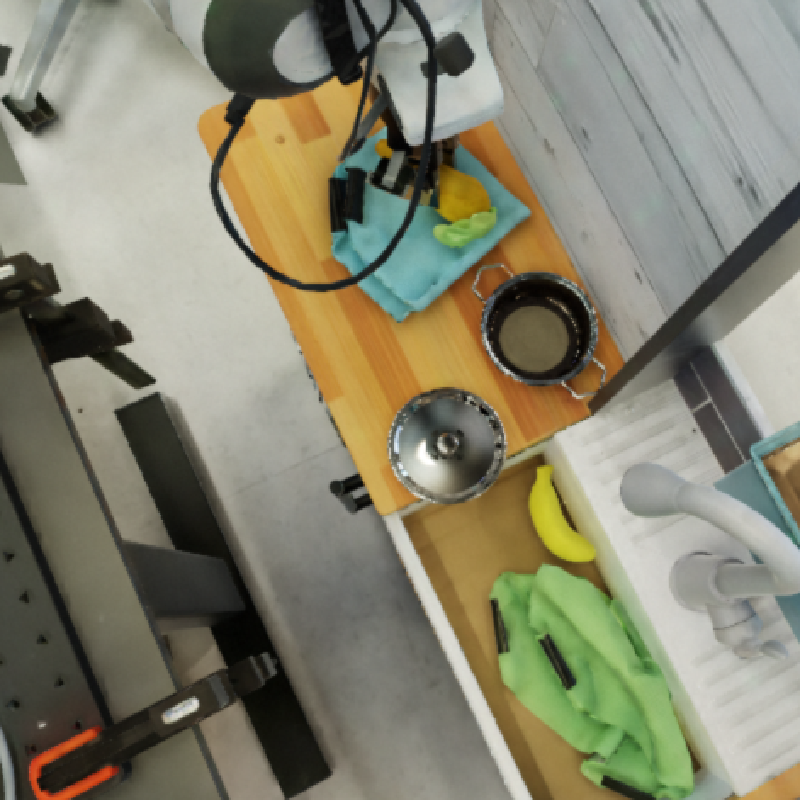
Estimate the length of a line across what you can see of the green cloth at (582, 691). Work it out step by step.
Real span ≈ 11.4 cm
Edges: (538, 718), (648, 653)
Span in pixels = √((648 - 538)² + (718 - 653)²) = 128 px
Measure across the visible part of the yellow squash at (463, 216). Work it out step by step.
Real span ≈ 6.0 cm
Edges: (460, 247), (469, 175)
Span in pixels = √((469 - 460)² + (247 - 175)²) = 73 px
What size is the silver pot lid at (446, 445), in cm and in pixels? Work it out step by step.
Real span ≈ 9.8 cm
Edges: (387, 445), (505, 445)
Span in pixels = 505 - 387 = 118 px
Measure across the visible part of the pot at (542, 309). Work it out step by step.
Real span ≈ 9.9 cm
Edges: (482, 340), (597, 320)
Span in pixels = √((597 - 482)² + (340 - 320)²) = 117 px
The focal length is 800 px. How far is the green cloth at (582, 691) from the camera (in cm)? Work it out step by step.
Distance = focal length · real span / span in pixels = 800 · 11.4 / 128 = 71.2 cm
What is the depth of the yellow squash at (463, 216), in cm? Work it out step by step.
Distance = focal length · real span / span in pixels = 800 · 6.0 / 73 = 65.8 cm
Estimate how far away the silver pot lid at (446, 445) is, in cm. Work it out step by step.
Distance = focal length · real span / span in pixels = 800 · 9.8 / 118 = 66.4 cm
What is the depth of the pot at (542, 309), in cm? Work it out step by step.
Distance = focal length · real span / span in pixels = 800 · 9.9 / 117 = 67.7 cm
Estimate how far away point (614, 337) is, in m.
0.700
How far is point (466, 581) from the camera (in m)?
0.729
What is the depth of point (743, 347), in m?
1.333
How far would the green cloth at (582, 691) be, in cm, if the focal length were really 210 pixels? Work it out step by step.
Distance = focal length · real span / span in pixels = 210 · 11.4 / 128 = 18.7 cm
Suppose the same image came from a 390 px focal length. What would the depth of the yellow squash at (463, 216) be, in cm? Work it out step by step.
Distance = focal length · real span / span in pixels = 390 · 6.0 / 73 = 32.1 cm
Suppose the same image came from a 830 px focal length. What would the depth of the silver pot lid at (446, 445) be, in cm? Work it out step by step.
Distance = focal length · real span / span in pixels = 830 · 9.8 / 118 = 68.9 cm
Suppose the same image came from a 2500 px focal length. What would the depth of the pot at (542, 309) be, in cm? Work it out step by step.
Distance = focal length · real span / span in pixels = 2500 · 9.9 / 117 = 211.5 cm
